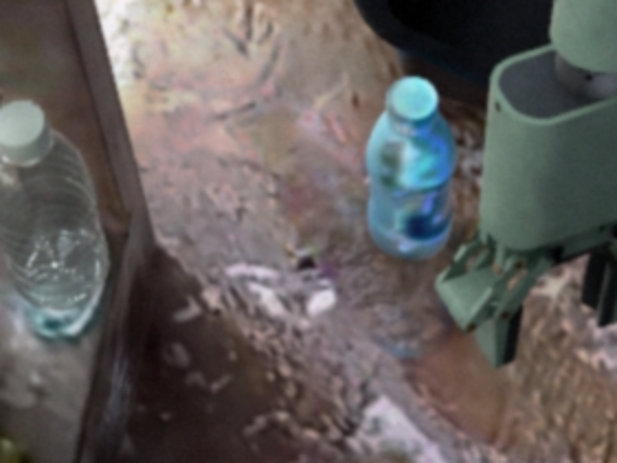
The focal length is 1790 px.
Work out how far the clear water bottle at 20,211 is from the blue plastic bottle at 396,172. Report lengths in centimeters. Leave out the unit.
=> 25.7
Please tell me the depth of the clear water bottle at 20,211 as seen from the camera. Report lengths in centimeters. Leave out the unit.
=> 97.1
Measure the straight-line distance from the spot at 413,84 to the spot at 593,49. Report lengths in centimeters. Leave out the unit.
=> 32.1
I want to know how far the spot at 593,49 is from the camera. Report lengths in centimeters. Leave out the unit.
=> 76.9
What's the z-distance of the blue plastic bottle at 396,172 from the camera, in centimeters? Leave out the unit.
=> 111.6
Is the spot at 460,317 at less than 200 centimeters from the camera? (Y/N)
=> Y
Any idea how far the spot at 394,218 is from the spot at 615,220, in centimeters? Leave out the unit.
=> 30.0
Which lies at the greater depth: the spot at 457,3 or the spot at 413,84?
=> spot at 457,3
